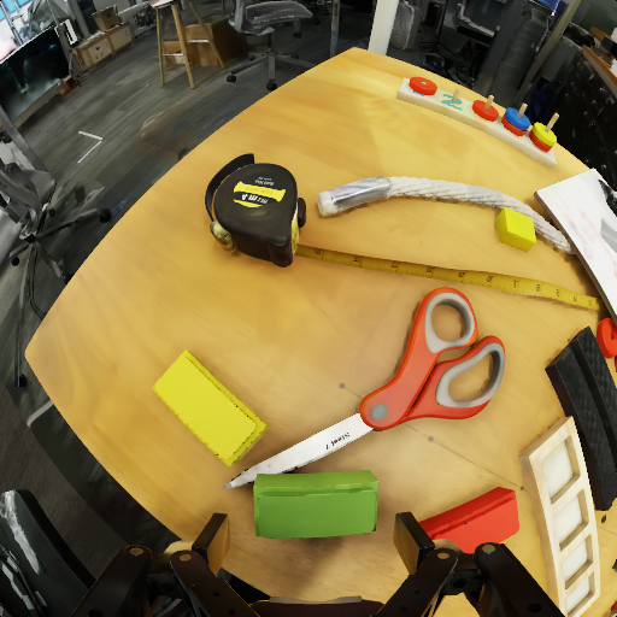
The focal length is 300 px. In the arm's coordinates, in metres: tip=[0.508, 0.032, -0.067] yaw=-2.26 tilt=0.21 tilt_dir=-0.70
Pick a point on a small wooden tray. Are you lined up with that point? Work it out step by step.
Small wooden tray: at (562, 476)
Spot straight below the gripper: (312, 511)
Offset right in the image ≈ 0.187 m
Offset up in the image ≈ -0.009 m (as if seen from straight overhead; perspective puts the point's pixel above the landing spot)
Image right, in the arm's axes = (cos(yaw), sin(yaw)) = (cos(-2.26), sin(-2.26)) = (-0.636, -0.772)
Image up, in the arm's axes = (-sin(yaw), cos(yaw)) = (0.772, -0.636)
Move = offset right × image right + offset up × image up = 0.187 × (-0.636, -0.772) + (-0.009) × (0.772, -0.636) = (-0.126, -0.139) m
Goal = tip + move = (0.508, 0.032) + (-0.126, -0.139) = (0.382, -0.107) m
Distance to move = √((-0.126)² + (-0.139)²) = 0.188 m
Lined up (within 0.02 m)? 0.188 ≥ 0.02, so no
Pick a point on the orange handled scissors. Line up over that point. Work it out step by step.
Orange handled scissors: at (382, 405)
Spot straight below the gripper: (312, 511)
Offset right in the image ≈ 0.040 m
Offset up in the image ≈ 0.064 m
Image right, in the arm's axes = (cos(yaw), sin(yaw)) = (cos(-2.26), sin(-2.26)) = (-0.636, -0.772)
Image up, in the arm's axes = (-sin(yaw), cos(yaw)) = (0.772, -0.636)
Move = offset right × image right + offset up × image up = 0.040 × (-0.636, -0.772) + 0.064 × (0.772, -0.636) = (0.024, -0.072) m
Goal = tip + move = (0.508, 0.032) + (0.024, -0.072) = (0.532, -0.040) m
Distance to move = √(0.024² + (-0.072)²) = 0.076 m
Lined up to begin with (within 0.02 m)? 0.076 ≥ 0.02, so no
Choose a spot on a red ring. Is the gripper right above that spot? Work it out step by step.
Red ring: at (415, 84)
Spot straight below the gripper: (312, 511)
Offset right in the image ≈ 0.121 m
Offset up in the image ≈ 0.397 m
Image right, in the arm's axes = (cos(yaw), sin(yaw)) = (cos(-2.26), sin(-2.26)) = (-0.636, -0.772)
Image up, in the arm's axes = (-sin(yaw), cos(yaw)) = (0.772, -0.636)
Move = offset right × image right + offset up × image up = 0.121 × (-0.636, -0.772) + 0.397 × (0.772, -0.636) = (0.230, -0.346) m
Goal = tip + move = (0.508, 0.032) + (0.230, -0.346) = (0.738, -0.314) m
Distance to move = √(0.230² + (-0.346)²) = 0.415 m
Lined up (within 0.02 m)? 0.415 ≥ 0.02, so no
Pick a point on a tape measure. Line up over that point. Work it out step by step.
Tape measure: at (257, 212)
Spot straight below the gripper: (312, 511)
Offset right in the image ≈ -0.035 m
Offset up in the image ≈ 0.177 m
Image right, in the arm's axes = (cos(yaw), sin(yaw)) = (cos(-2.26), sin(-2.26)) = (-0.636, -0.772)
Image up, in the arm's axes = (-sin(yaw), cos(yaw)) = (0.772, -0.636)
Move = offset right × image right + offset up × image up = -0.035 × (-0.636, -0.772) + 0.177 × (0.772, -0.636) = (0.159, -0.086) m
Goal = tip + move = (0.508, 0.032) + (0.159, -0.086) = (0.667, -0.054) m
Distance to move = √(0.159² + (-0.086)²) = 0.181 m
Lined up to begin with (within 0.02 m)? 0.181 ≥ 0.02, so no
